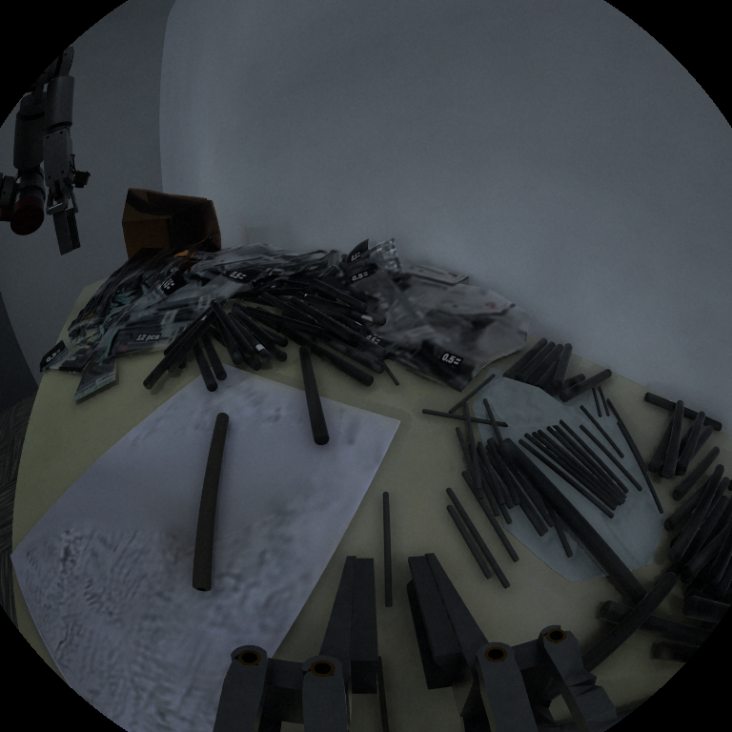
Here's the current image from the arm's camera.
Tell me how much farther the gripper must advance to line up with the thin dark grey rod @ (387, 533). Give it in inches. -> Approx. 1.3 in.
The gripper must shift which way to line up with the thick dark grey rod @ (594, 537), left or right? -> Right, I think.
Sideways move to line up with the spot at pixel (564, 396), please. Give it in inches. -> Roughly 6.8 in right.
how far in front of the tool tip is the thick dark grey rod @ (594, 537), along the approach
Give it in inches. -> That'd be 0.3 in.
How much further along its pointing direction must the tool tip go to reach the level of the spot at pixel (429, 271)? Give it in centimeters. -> Roughly 28.0 cm.
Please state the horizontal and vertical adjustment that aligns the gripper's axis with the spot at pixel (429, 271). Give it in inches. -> It's 3.2 in right and 10.1 in up.
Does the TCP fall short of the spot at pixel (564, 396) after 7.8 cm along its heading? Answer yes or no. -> Yes.
